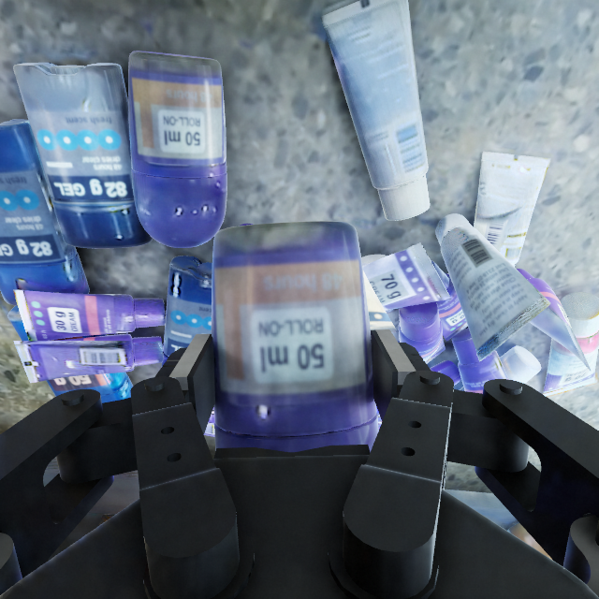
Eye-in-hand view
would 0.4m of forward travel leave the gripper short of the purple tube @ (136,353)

no

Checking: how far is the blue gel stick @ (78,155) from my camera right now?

0.261m

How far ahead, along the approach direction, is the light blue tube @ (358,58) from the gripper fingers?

0.138m

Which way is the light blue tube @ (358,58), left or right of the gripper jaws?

right

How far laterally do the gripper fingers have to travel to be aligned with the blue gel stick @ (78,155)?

left by 0.131m

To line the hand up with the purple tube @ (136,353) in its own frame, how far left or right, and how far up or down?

left by 0.123m, down by 0.070m

